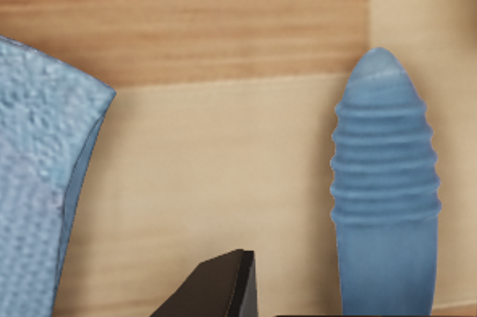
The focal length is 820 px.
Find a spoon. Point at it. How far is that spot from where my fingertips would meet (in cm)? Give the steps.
Where the fingertips would meet: at (369, 308), depth ≈ 16.3 cm
Spoon: at (369, 146), depth ≈ 15.8 cm
Forward = object depth − fingertip depth = 15.8 − 16.3 = -0.5 cm
Right of the fingertips ≈ 0.0 cm
Down from the fingertips ≈ -3.2 cm
Distance = √(forward² + right² + down²) = √((-0.5)² + 0.0² + (-3.2)²) = 3.2 cm
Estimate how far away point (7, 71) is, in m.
0.143
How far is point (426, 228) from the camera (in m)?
0.166
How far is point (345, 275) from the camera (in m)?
0.166
